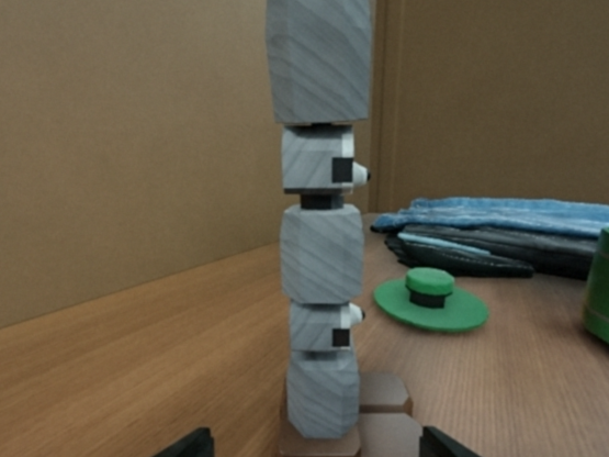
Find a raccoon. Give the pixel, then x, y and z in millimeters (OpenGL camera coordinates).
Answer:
(317,343), at (5, -39, -81)

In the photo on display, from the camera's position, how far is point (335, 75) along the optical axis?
63mm

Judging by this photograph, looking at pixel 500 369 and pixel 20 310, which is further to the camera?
pixel 20 310

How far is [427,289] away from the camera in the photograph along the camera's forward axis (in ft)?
0.651

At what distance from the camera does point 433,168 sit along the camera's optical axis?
74.1 cm

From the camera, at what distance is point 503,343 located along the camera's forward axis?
16.5 cm

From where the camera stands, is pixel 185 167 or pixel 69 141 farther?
pixel 185 167

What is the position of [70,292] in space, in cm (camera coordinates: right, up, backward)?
(-21.4, -6.2, -24.6)

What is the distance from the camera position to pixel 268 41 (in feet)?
0.220

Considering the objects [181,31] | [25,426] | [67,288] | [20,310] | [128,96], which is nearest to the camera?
[25,426]

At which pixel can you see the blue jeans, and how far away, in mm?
(459, 216), 396 mm

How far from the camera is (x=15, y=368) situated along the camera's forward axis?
166 mm

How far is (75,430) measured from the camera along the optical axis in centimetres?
12.1

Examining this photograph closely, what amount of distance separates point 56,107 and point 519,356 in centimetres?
40.5

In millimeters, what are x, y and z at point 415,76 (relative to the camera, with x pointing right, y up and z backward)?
(333, 438, -737)

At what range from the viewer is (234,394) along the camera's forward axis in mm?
135

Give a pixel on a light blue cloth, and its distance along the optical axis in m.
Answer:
[463, 248], 0.313 m

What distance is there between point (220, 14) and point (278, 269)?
34.2cm

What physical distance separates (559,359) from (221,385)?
0.212m

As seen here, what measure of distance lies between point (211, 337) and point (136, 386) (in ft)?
0.167

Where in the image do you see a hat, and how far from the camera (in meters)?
[402,298], 0.220 meters
